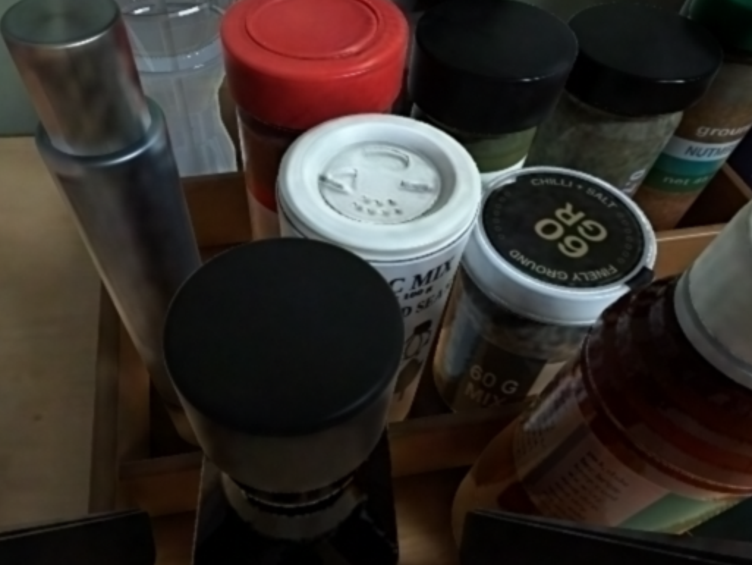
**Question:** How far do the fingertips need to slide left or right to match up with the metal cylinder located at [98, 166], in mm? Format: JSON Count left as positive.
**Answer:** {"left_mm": 38}

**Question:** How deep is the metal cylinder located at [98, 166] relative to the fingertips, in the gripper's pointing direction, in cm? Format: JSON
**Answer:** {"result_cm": 3.4}

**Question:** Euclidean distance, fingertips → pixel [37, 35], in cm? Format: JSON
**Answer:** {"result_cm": 9.3}

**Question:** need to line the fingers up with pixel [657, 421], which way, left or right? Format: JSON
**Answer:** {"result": "right"}

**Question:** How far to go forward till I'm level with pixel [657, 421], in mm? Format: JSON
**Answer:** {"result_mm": 7}

